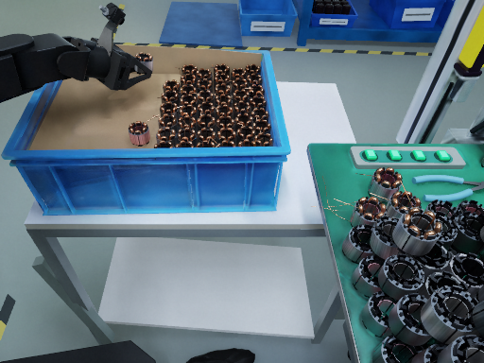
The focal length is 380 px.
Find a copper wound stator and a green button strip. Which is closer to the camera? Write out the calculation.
Copper wound stator: pixel (145, 60), depth ≈ 75.7 cm
Green button strip: pixel (359, 160), depth ≈ 54.7 cm
Compare the depths: 54.7 < 75.7
Closer to the camera: green button strip
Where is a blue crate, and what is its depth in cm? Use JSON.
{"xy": [177, 175], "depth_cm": 68.8}
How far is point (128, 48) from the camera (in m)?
0.843
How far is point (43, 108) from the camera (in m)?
0.739
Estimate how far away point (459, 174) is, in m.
0.548
